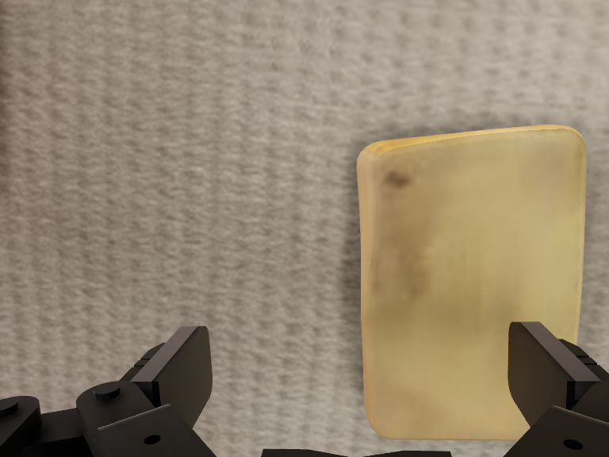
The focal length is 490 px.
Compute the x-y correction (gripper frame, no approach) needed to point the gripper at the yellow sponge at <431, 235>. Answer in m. right by 0.024 and up by 0.031
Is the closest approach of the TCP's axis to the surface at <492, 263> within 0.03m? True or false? false
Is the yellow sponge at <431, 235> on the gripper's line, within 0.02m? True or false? false
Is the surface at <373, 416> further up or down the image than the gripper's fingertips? down
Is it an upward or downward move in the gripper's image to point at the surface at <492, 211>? up
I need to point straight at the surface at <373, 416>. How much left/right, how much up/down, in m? right by 0.008 and down by 0.036
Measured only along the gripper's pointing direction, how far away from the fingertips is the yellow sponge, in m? 0.020
